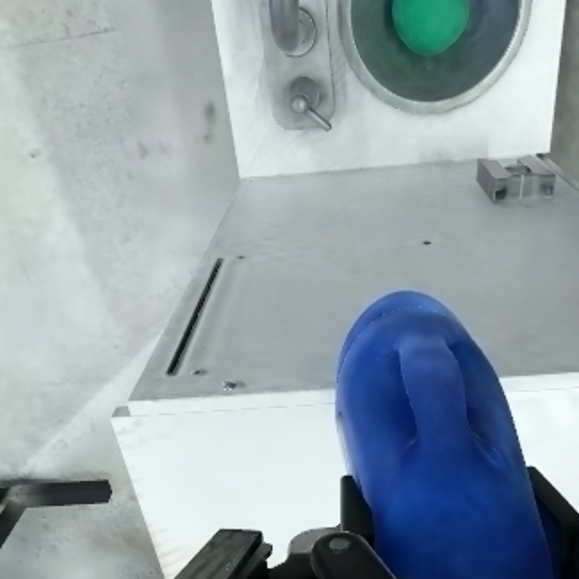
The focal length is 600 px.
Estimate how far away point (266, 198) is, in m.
0.536
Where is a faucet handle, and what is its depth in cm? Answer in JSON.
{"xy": [307, 91], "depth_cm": 50.9}
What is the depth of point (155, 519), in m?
0.316
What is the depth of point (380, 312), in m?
0.191
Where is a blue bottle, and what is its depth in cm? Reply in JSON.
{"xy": [428, 515], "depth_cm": 12.6}
